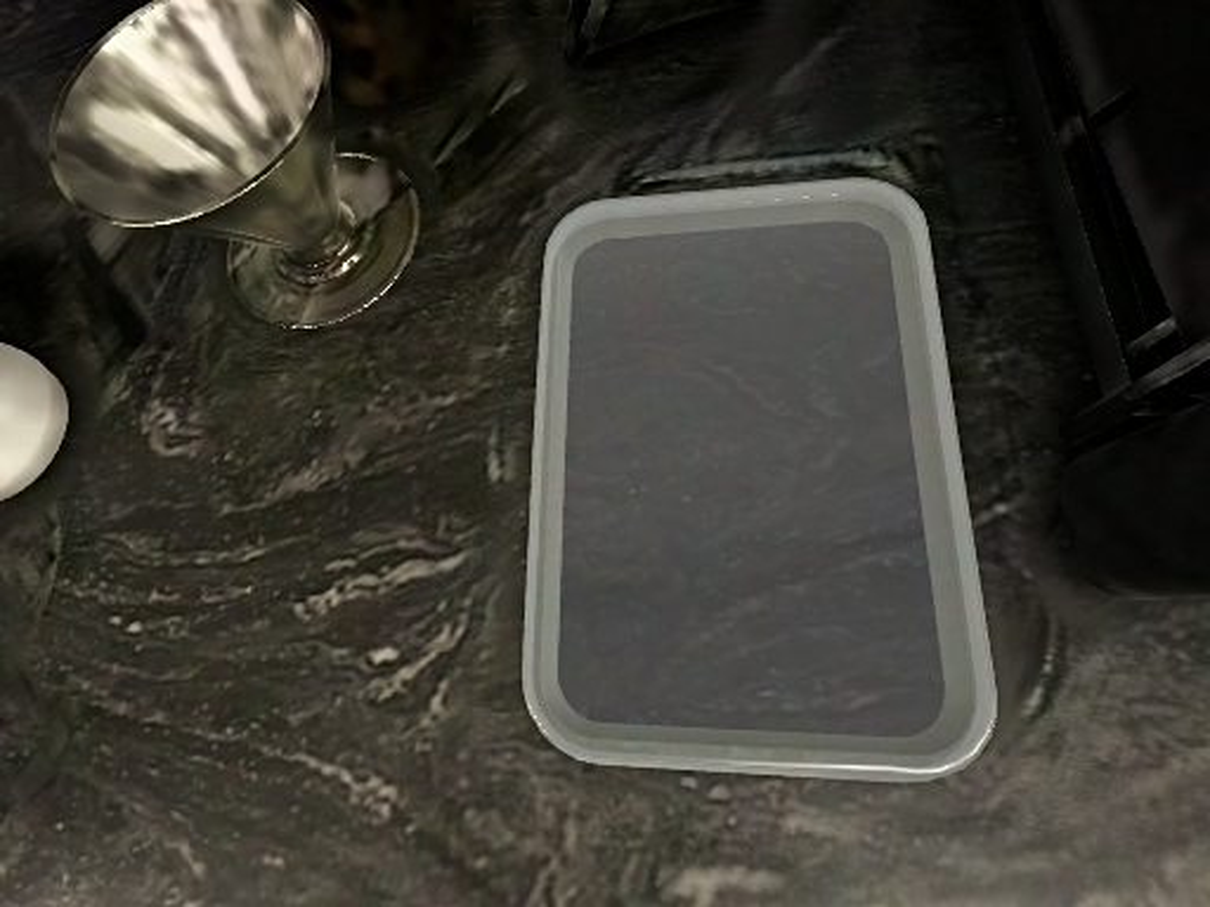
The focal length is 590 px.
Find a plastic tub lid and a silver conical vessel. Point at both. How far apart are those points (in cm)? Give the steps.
Plastic tub lid: pixel (771, 523), depth ≈ 21.7 cm
Silver conical vessel: pixel (164, 131), depth ≈ 24.1 cm
Gap in the image plane ≈ 28.7 cm
Depth gap = 24.1 - 21.7 = 2.4 cm
Total distance = √(gap in the image plane² + depth gap²) = √(28.7² + 2.4²) = 28.8 cm
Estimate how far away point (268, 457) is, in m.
0.26
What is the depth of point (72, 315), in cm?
29.6
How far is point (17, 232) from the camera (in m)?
0.32
